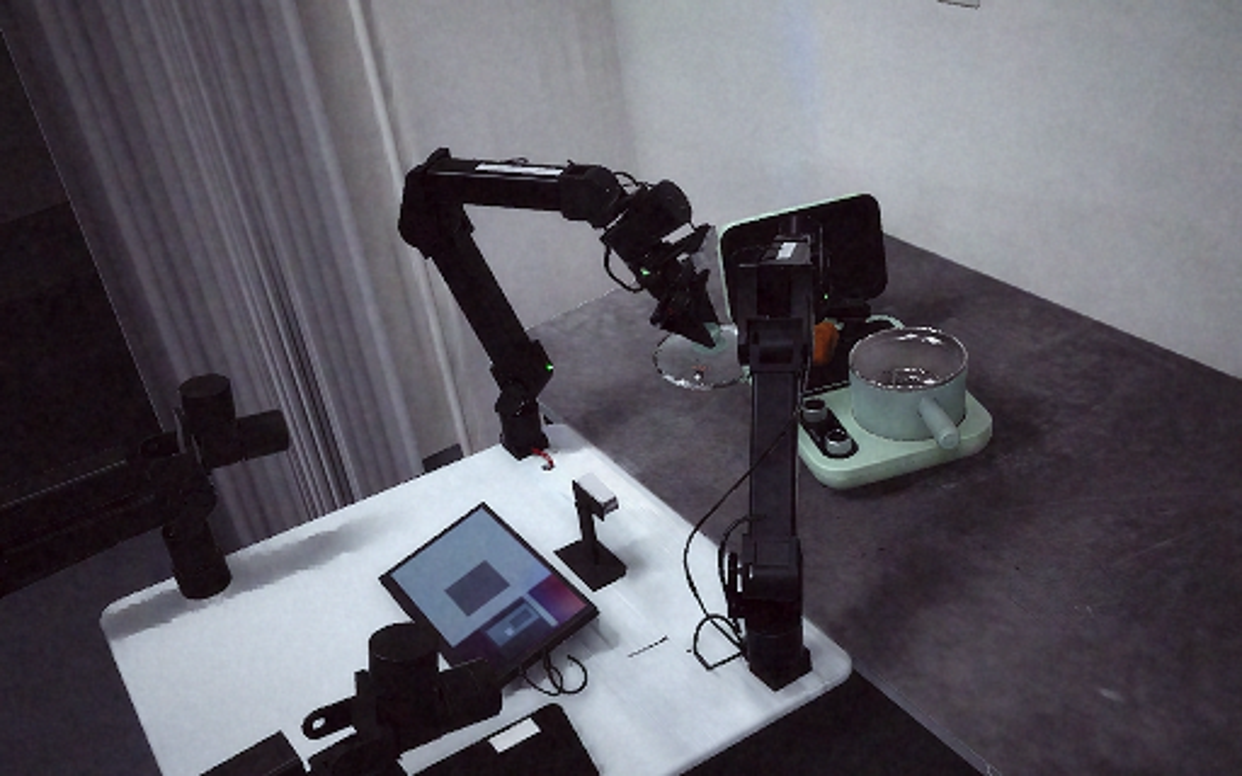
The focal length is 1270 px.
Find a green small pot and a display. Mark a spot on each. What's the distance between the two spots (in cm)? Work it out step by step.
Green small pot: pixel (915, 345), depth ≈ 179.7 cm
Display: pixel (469, 595), depth ≈ 157.6 cm
Difference across the image ≈ 68.4 cm
Depth difference = 179.7 − 157.6 = 22.1 cm
Straight-line distance = √(difference across the image² + depth difference²) = √(68.4² + 22.1²) = 71.9 cm
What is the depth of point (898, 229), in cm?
233.7
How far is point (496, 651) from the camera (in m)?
1.49
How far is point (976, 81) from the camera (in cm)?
202.9
